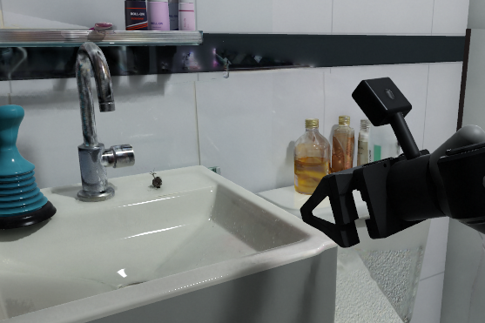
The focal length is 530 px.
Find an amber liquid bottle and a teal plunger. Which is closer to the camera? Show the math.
Amber liquid bottle: at (306, 173), depth ~ 106.8 cm
Teal plunger: at (10, 173), depth ~ 68.2 cm
Depths: 68.2 < 106.8
Answer: teal plunger
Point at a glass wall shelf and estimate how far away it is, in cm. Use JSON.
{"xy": [63, 38], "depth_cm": 76.0}
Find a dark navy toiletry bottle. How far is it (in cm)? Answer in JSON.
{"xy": [133, 15], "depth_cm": 82.3}
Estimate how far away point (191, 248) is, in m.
0.785
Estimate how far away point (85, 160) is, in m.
0.774
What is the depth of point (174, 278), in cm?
56.2
